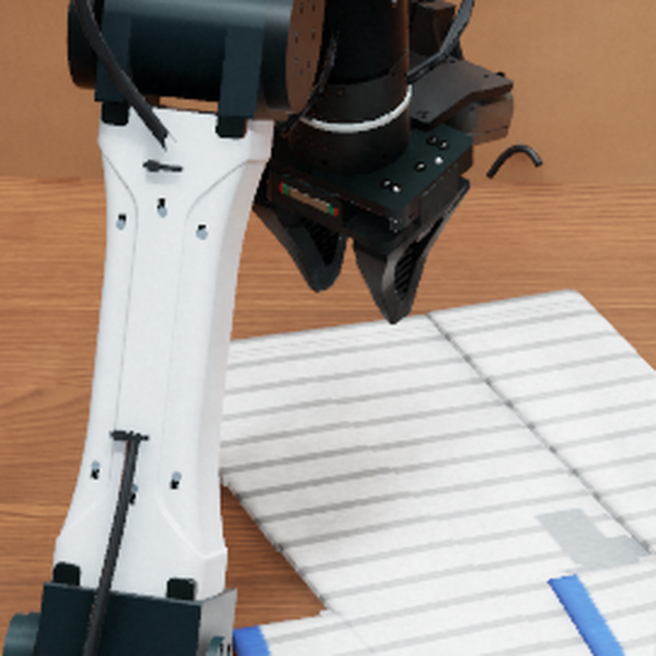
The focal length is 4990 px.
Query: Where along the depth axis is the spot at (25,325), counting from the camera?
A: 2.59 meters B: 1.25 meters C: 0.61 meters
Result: A: 2.59 meters
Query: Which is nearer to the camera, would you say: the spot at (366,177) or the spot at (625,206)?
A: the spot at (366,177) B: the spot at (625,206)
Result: A: the spot at (366,177)
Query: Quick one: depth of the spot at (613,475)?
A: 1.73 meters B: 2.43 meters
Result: B: 2.43 meters
